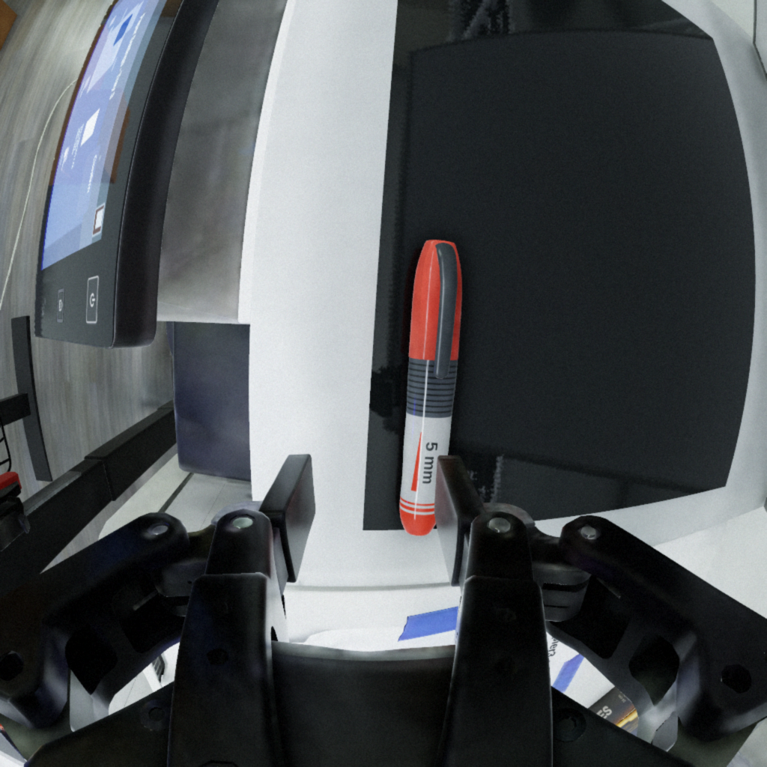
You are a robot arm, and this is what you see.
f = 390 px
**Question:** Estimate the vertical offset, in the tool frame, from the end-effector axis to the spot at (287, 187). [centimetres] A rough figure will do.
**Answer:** It's 11 centimetres up in the gripper's frame.

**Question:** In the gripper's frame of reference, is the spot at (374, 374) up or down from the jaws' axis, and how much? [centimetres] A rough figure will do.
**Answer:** The gripper should go 2 centimetres up.

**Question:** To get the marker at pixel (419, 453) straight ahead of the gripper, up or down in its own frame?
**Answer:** Shift down.

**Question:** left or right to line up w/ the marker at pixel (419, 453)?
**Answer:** That's right.

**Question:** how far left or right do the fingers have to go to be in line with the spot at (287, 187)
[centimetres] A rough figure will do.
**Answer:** I'd say 4 centimetres to the left.

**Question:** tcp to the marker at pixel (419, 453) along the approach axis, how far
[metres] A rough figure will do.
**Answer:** 0.05 metres from the fingertips.

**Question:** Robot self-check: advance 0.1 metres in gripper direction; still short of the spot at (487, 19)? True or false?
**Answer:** false

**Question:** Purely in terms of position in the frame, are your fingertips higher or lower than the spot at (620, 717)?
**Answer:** In the frame, the fingertips appear higher than the spot at (620, 717).

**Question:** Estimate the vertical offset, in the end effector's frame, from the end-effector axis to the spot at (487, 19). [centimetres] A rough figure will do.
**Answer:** It's 23 centimetres up.

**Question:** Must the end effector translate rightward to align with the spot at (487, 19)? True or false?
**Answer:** true

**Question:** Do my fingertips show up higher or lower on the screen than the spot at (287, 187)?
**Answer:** The fingertips are lower in the shot.

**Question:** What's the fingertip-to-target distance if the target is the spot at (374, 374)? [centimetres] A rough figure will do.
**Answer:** Around 6 centimetres to the spot at (374, 374).

